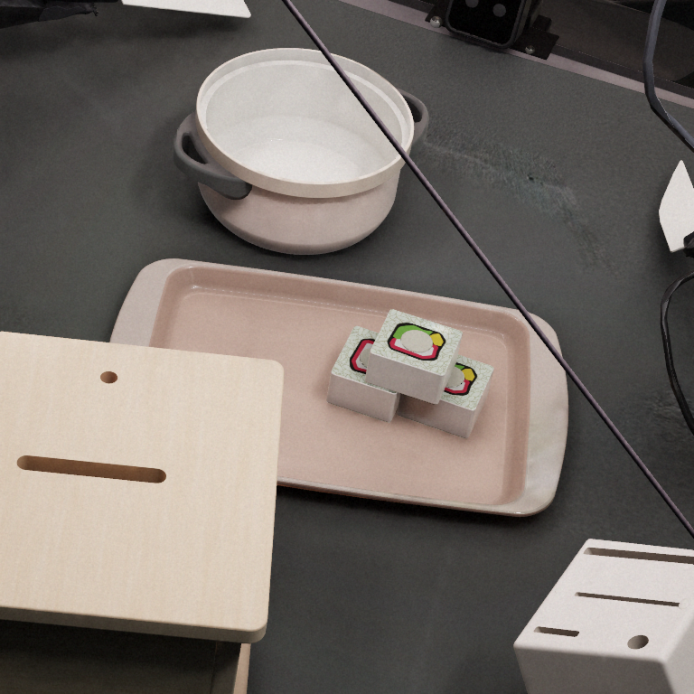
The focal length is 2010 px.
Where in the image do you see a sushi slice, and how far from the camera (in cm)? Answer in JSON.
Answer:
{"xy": [399, 366], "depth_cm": 98.3}

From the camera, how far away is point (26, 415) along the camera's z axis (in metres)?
0.83

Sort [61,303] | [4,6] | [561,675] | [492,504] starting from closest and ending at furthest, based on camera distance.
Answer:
[561,675]
[492,504]
[61,303]
[4,6]

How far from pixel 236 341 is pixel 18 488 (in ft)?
0.83

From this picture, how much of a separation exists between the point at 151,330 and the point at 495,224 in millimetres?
225

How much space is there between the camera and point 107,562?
782mm

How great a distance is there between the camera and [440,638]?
918 millimetres

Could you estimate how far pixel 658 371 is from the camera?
106.5 cm

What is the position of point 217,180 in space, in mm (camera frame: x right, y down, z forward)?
(-68, -88, 1059)

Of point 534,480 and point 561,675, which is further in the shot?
point 534,480

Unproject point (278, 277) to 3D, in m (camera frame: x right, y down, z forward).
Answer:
(-0.036, -0.036, 1.062)

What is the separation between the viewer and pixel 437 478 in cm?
98.6

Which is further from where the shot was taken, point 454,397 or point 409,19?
point 409,19

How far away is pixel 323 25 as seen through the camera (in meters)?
1.26

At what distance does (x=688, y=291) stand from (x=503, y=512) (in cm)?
22.1

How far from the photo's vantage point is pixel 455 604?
3.063 ft

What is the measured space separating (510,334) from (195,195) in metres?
0.20

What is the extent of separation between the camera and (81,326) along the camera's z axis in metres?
1.03
